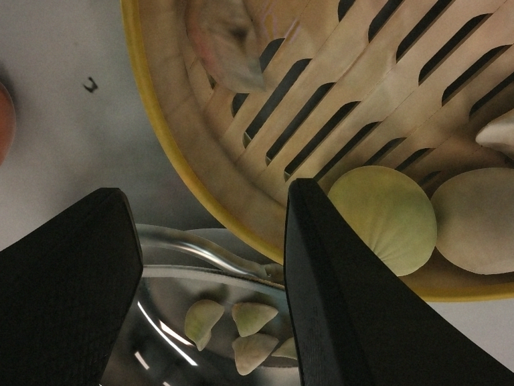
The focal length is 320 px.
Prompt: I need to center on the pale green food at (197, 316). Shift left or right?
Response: The pale green food at (197, 316)? left.

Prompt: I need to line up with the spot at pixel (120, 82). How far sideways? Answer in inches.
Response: For the spot at pixel (120, 82): 3 in left.

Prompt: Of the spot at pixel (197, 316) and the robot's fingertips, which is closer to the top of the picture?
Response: The robot's fingertips are nearer the top of the picture than the spot at pixel (197, 316).

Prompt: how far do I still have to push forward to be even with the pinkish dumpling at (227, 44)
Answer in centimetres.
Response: About 8 cm along the axis.

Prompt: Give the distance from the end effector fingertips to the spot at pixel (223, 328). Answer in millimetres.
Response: About 280 mm straight-line.

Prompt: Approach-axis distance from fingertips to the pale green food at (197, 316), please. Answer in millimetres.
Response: I'd say 119 mm.

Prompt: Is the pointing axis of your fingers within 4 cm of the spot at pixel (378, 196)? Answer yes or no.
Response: no

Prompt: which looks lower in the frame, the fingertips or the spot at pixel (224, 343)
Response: In the frame, the spot at pixel (224, 343) appears lower than the fingertips.

